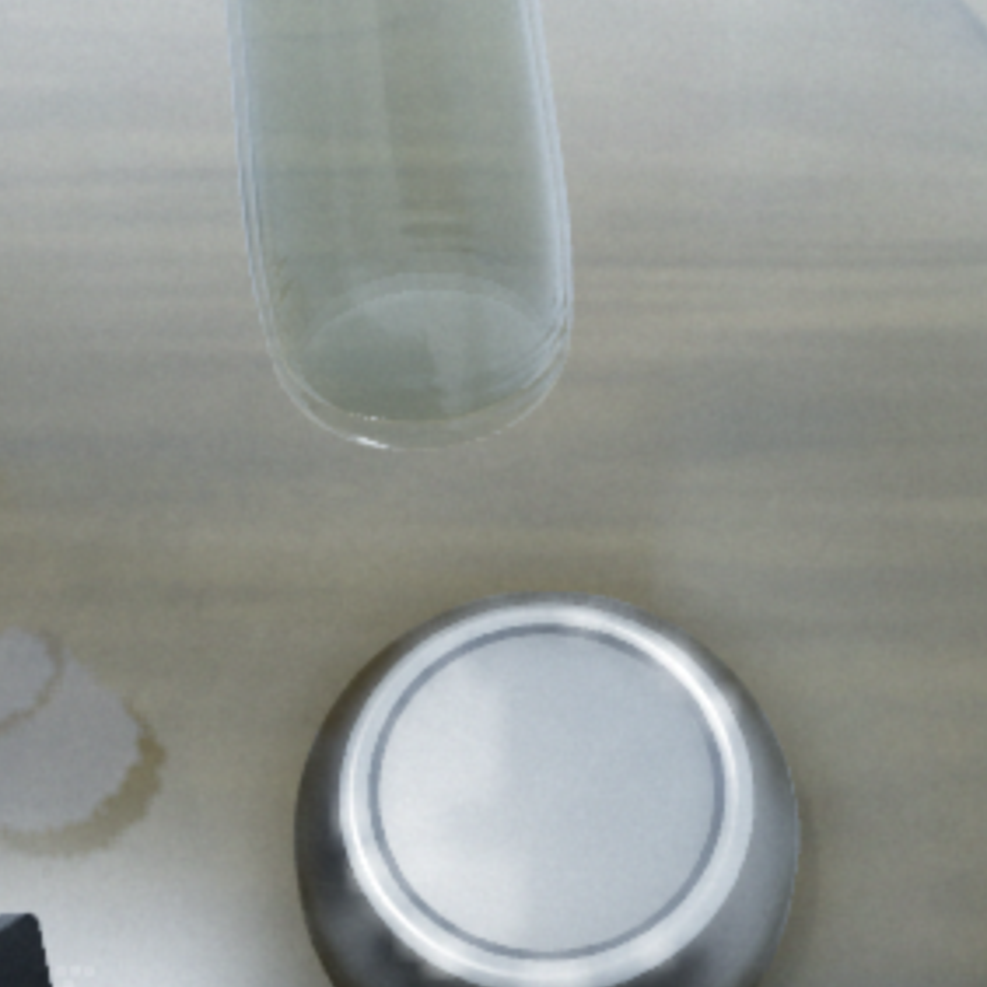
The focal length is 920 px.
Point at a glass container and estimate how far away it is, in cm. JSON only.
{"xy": [404, 169], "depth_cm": 12.8}
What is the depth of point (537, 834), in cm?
10.7
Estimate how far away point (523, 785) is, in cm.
11.1
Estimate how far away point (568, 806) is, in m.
0.109
